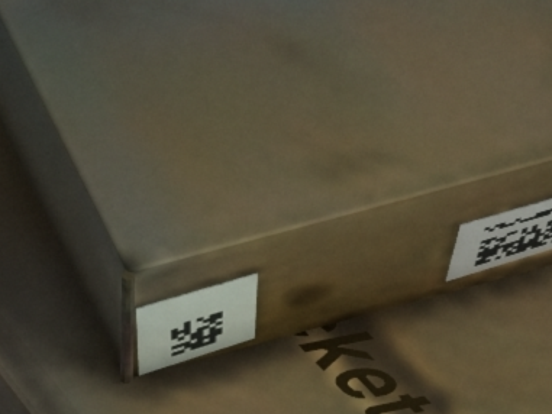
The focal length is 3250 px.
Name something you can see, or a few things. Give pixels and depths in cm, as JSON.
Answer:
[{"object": "small brown box", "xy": [233, 187], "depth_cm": 75.4}]

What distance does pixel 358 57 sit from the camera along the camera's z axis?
0.778 metres

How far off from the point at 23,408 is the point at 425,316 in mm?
101

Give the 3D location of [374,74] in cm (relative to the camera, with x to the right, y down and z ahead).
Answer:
(2.4, -3.2, 77.5)

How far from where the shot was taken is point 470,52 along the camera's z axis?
2.560ft

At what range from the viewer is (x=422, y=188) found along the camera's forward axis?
757mm

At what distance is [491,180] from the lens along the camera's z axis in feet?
2.500

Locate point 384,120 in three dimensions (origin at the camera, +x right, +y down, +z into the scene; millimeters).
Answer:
(26, -20, 767)

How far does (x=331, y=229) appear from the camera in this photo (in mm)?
755

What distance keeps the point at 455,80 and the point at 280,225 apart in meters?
0.061

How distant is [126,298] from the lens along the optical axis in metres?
0.746

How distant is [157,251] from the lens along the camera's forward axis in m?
0.743

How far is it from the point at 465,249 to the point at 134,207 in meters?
0.087

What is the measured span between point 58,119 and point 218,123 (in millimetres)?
37

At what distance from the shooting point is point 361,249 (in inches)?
30.23
